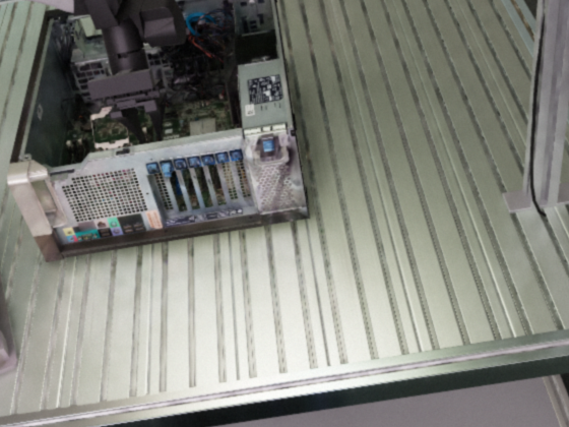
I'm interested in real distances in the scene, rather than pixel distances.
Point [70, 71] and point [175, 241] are 0.44 meters apart.
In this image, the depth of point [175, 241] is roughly 1.29 meters.
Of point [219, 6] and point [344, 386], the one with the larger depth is point [219, 6].
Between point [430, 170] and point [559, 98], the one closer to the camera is point [559, 98].
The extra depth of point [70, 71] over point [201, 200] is 0.24 meters.
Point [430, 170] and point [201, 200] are 0.36 meters apart.
